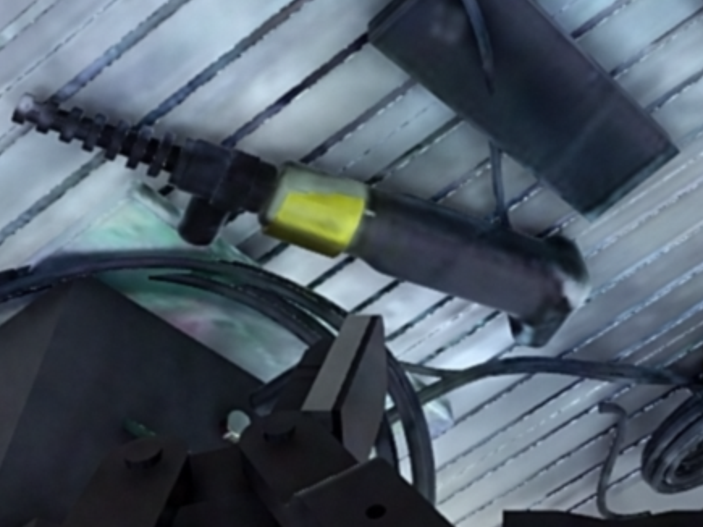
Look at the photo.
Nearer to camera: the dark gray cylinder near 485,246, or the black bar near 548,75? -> Pretty sure it's the black bar.
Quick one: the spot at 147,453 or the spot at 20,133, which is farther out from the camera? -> The spot at 20,133 is the farther one.
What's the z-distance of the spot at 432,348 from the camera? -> 18.2 inches.
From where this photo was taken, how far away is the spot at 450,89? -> It's roughly 12.9 inches from the lens.
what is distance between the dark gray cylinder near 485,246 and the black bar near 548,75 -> Estimated: 3.6 inches.
